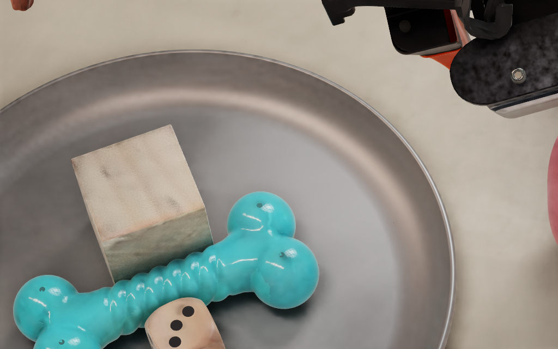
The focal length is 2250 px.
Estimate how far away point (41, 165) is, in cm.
106.6
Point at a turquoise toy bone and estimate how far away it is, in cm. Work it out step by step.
Position in the image: (271, 224)
Endpoints: (35, 343), (298, 239)
Span in pixels = √((298 - 35)² + (343 - 239)²) = 283 px
Real span ≈ 12.3 cm
Distance from the camera = focal length · real span / span in pixels = 2250 · 12.3 / 283 = 97.8 cm
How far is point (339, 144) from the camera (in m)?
1.05
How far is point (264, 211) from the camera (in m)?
1.00
